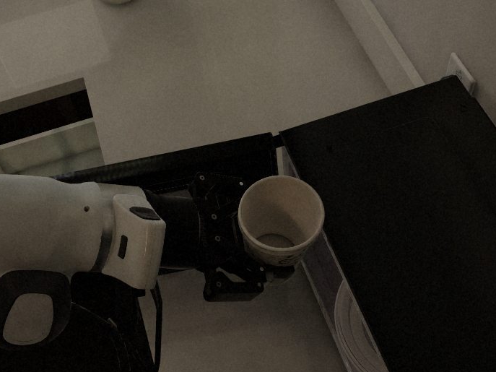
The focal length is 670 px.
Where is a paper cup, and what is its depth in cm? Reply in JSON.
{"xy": [279, 222], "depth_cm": 76.9}
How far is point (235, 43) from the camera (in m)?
1.483
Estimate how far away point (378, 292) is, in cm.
79.9
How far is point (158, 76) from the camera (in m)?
1.459
